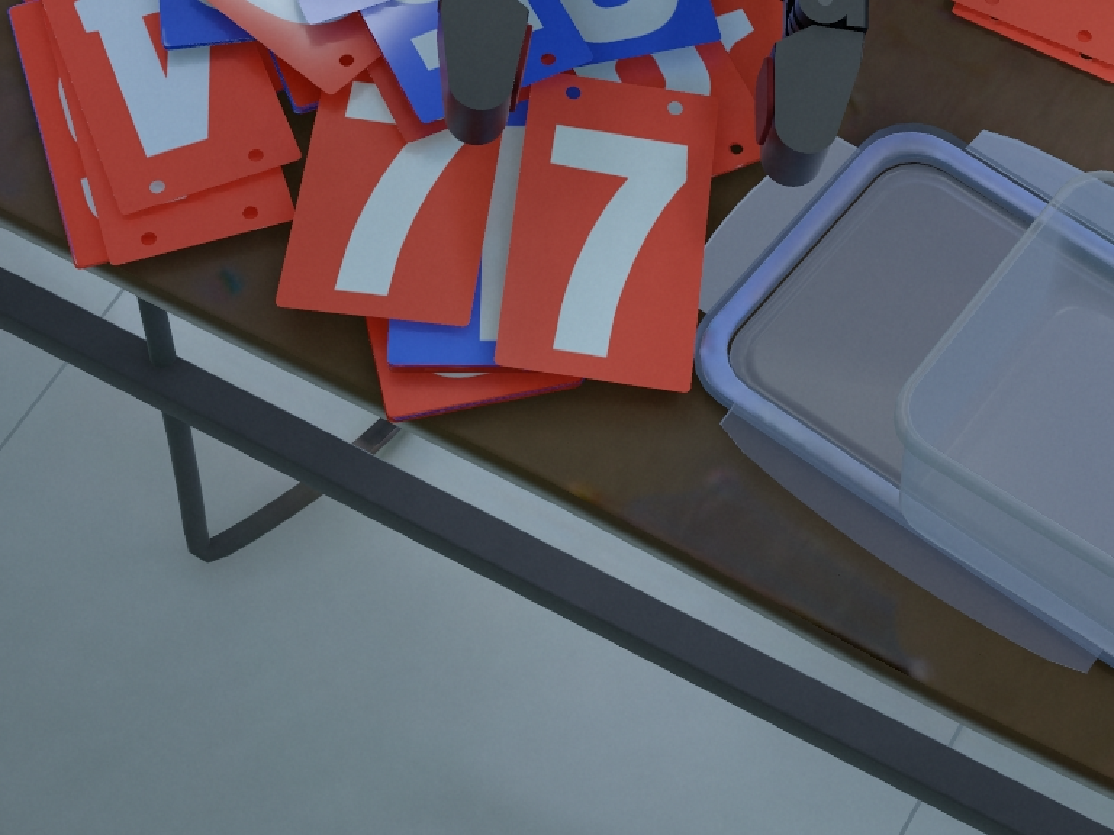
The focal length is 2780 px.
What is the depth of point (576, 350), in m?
1.10
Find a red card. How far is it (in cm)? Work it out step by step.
Location: (630, 323)
Edges: (513, 218), (704, 244)
Size in pixels = sqrt((704 - 513)**2 + (244 - 218)**2) = 193 px
Real size ~ 7.8 cm
Distance = focal length * real size / size in pixels = 2780 * 7.8 / 193 = 112.4 cm
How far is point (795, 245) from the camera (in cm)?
113.3
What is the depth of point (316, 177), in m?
1.14
